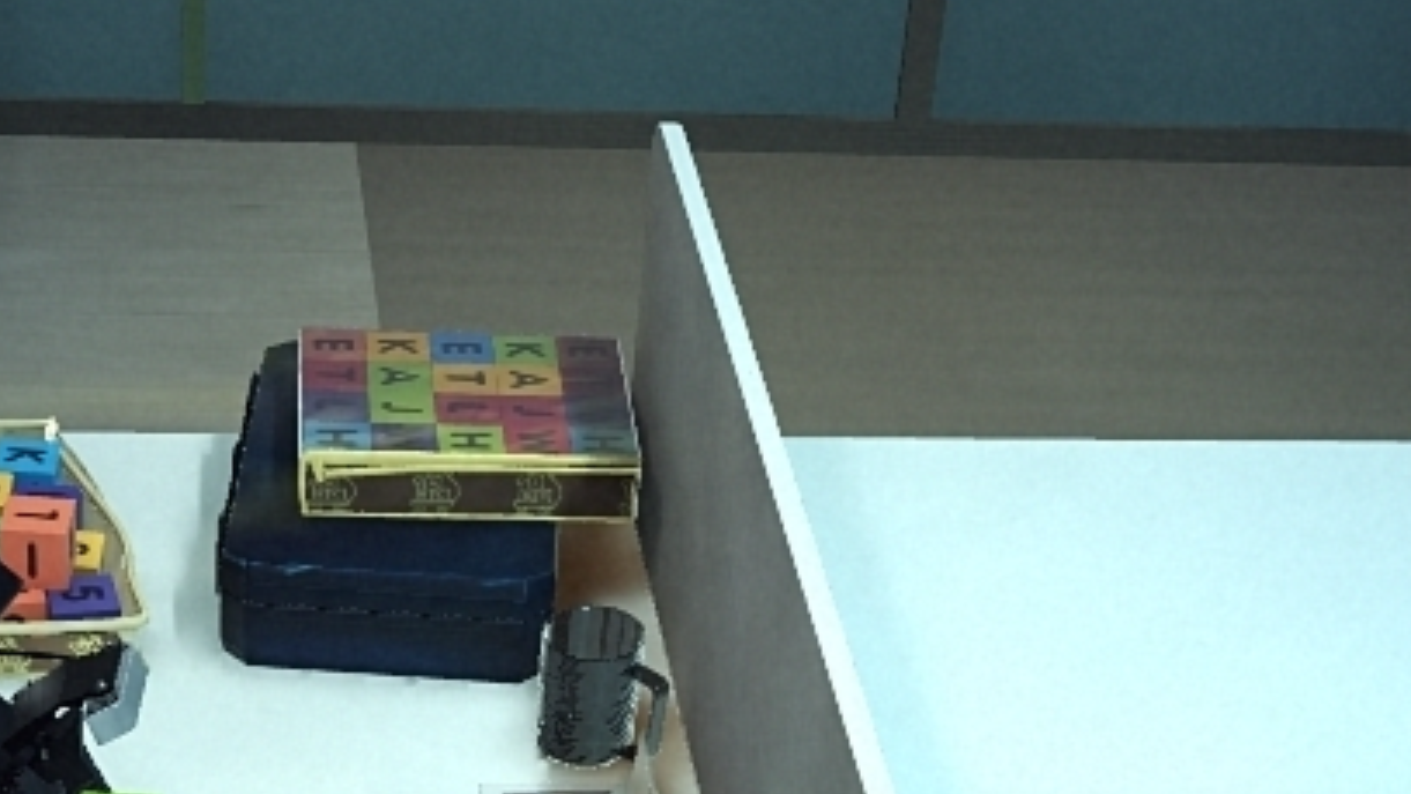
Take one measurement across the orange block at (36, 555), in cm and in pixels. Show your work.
Physical size ≈ 6.9 cm
Edge pixels: (36, 495), (36, 589)
Apparent size = 589 - 495 = 94 px
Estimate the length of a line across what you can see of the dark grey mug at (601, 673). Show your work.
Physical size ≈ 11.4 cm
Edge pixels: (601, 606), (601, 765)
Apparent size = 765 - 606 = 159 px
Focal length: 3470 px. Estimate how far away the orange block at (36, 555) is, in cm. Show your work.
Distance = focal length · physical size / apparent size = 3470 · 6.9 / 94 = 254.7 cm
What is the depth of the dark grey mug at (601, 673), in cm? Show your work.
Distance = focal length · physical size / apparent size = 3470 · 11.4 / 159 = 248.8 cm
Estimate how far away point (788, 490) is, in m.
2.168
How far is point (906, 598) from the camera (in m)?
2.724
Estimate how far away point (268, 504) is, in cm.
257.6
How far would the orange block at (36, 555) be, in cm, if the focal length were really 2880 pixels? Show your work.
Distance = focal length · physical size / apparent size = 2880 · 6.9 / 94 = 211.4 cm
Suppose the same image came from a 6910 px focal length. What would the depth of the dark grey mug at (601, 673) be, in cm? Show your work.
Distance = focal length · physical size / apparent size = 6910 · 11.4 / 159 = 495.4 cm
